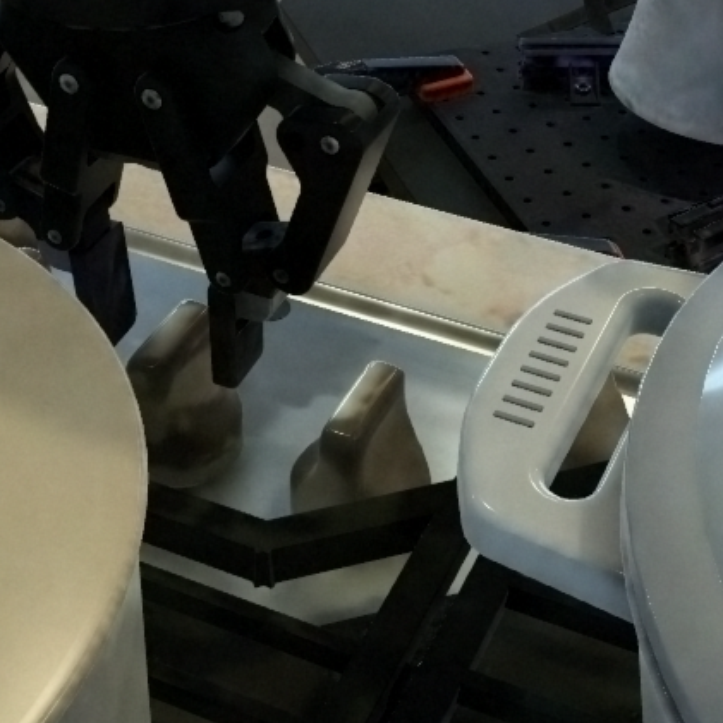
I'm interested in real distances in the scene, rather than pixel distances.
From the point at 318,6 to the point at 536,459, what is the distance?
34.57 inches

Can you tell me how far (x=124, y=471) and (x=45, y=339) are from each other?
40mm

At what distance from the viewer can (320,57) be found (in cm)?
104.7

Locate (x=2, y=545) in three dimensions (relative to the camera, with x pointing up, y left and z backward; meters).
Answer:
(-0.029, 0.057, -0.241)

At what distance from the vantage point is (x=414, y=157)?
0.95 m

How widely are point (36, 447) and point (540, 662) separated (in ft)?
0.70

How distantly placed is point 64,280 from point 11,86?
0.427 ft

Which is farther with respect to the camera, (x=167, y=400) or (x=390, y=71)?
(x=390, y=71)

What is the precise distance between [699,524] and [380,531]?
0.17 metres

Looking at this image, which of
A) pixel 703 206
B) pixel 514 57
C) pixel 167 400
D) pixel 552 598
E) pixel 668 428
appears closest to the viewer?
pixel 668 428

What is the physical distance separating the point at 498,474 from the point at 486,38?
0.84 metres

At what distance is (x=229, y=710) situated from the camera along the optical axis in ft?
1.19

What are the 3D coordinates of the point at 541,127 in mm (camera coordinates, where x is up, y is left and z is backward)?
(146, -112, -957)

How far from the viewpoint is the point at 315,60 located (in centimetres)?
105.1

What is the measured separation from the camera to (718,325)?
28.6cm

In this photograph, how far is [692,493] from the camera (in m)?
0.25

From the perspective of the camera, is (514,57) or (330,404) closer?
(330,404)

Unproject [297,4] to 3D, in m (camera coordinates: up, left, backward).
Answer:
(0.260, 0.046, -1.112)

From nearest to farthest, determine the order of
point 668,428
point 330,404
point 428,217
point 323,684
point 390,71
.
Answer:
point 668,428 < point 323,684 < point 330,404 < point 428,217 < point 390,71

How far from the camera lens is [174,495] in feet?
1.36

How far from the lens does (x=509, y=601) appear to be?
39.8cm

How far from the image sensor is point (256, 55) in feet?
1.25
